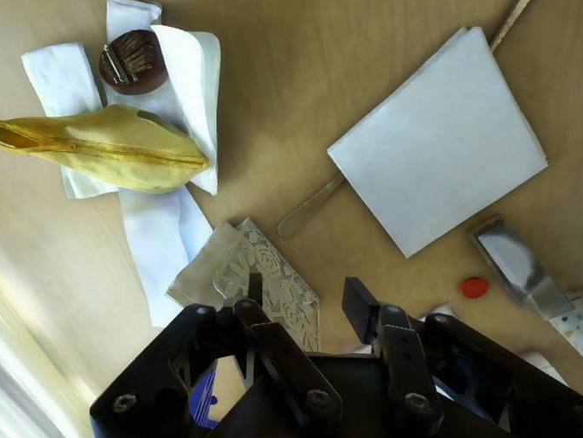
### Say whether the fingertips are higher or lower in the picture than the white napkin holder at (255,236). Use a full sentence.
The fingertips are lower in the picture.

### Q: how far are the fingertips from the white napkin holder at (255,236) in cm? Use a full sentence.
Right now, the white napkin holder at (255,236) is 18.5 centimeters from the gripper tips.

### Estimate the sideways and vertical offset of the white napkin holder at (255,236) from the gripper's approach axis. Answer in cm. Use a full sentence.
To line the gripper up with the white napkin holder at (255,236) in its own frame, it should move 3.0 centimeters left and 1.6 centimeters down.

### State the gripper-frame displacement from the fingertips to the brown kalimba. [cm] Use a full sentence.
The hand-frame displacement from the fingertips to the brown kalimba is 14.9 centimeters left, 17.3 centimeters up and 16.5 centimeters forward.

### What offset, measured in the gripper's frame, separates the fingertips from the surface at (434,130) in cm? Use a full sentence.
To bring the fingertips to the surface at (434,130), the gripper must move 15.3 centimeters right, 10.3 centimeters up and 14.3 centimeters forward.

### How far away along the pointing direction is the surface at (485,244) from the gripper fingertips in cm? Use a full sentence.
Along the tool axis, the surface at (485,244) sits beyond the tool tip by 13.8 centimeters.

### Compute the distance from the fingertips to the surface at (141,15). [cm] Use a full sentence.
The gap between the jaw tips and the surface at (141,15) is about 32.4 centimeters.

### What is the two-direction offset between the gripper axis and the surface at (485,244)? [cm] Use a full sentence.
In gripper coordinates, pointing the fingers straight at the surface at (485,244) calls for a shift of 23.1 centimeters right and 1.5 centimeters down.

